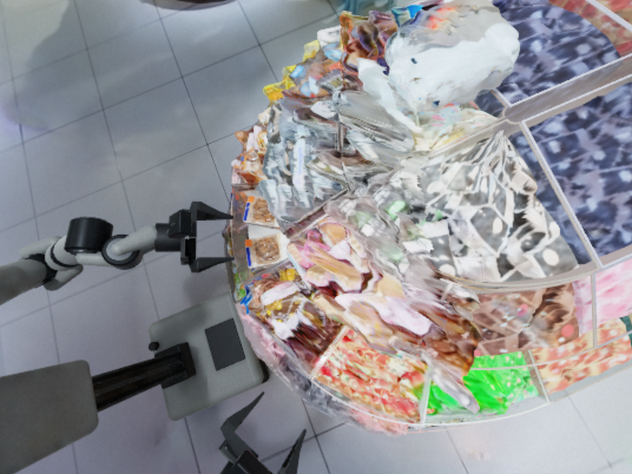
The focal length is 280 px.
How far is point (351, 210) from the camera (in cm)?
38.9
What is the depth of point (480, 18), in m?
0.360
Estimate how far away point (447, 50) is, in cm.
35.6
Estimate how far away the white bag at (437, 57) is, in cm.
35.7
